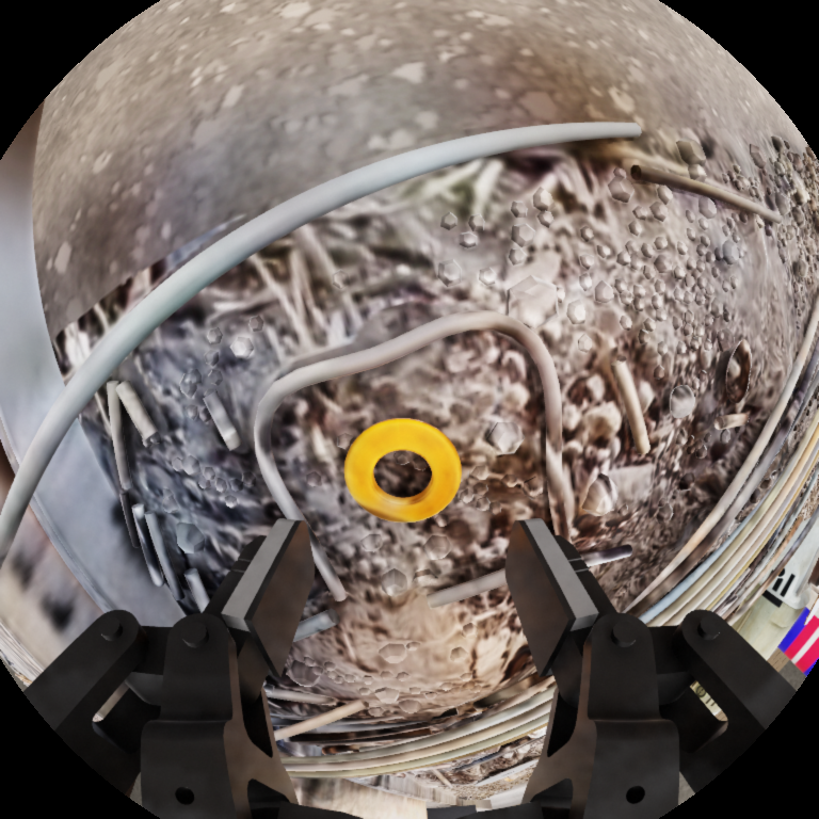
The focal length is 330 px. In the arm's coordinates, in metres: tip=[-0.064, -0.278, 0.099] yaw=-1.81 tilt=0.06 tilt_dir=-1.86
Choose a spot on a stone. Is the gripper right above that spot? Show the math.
Stone: at (683, 406)
Where the gripper would land: (403, 479)
Offset right in the picture ≈ 0.117 m
Offset up in the picture ≈ 0.033 m
Picture right, in the arm's axes = (cos(yaw), sin(yaw)) = (cos(-1.81), sin(-1.81)) = (-0.237, -0.972)
Picture up, in the arm's axes = (-sin(yaw), cos(yaw)) = (0.972, -0.237)
Move = offset right · picture right + offset up · picture up = 0.117 · (-0.237, -0.972) + 0.033 · (0.972, -0.237) = (0.004, -0.122) m
Target = tip + move = (-0.064, -0.278) + (0.004, -0.122) = (-0.060, -0.400) m
Length of the move = √(0.004² + (-0.122)²) = 0.122 m
Lined up (within 0.02 m)? 0.122 ≥ 0.02, so no
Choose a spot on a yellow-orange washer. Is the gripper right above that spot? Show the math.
Yellow-orange washer: at (387, 435)
Where the gripper would land: (403, 479)
Offset right in the picture ≈ -0.006 m
Offset up in the picture ≈ 0.023 m
Picture right, in the arm's axes = (cos(yaw), sin(yaw)) = (cos(-1.81), sin(-1.81)) = (-0.237, -0.972)
Picture up, in the arm's axes = (-sin(yaw), cos(yaw)) = (0.972, -0.237)
Move = offset right · picture right + offset up · picture up = -0.006 · (-0.237, -0.972) + 0.023 · (0.972, -0.237) = (0.024, 0.000) m
Target = tip + move = (-0.064, -0.278) + (0.024, 0.000) = (-0.040, -0.278) m
Length of the move = √(0.024² + 0.000²) = 0.024 m
Lined up (within 0.02 m)? 0.024 ≥ 0.02, so no
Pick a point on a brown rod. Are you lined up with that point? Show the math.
Brown rod: at (640, 175)
Where the gripper would land: (403, 479)
Offset right in the picture ≈ 0.091 m
Offset up in the picture ≈ 0.124 m
Picture right, in the arm's axes = (cos(yaw), sin(yaw)) = (cos(-1.81), sin(-1.81)) = (-0.237, -0.972)
Picture up, in the arm's axes = (-sin(yaw), cos(yaw)) = (0.972, -0.237)
Move = offset right · picture right + offset up · picture up = 0.091 · (-0.237, -0.972) + 0.124 · (0.972, -0.237) = (0.099, -0.118) m
Target = tip + move = (-0.064, -0.278) + (0.099, -0.118) = (0.035, -0.396) m
Length of the move = √(0.099² + (-0.118)²) = 0.154 m
Lined up (within 0.02 m)? 0.154 ≥ 0.02, so no
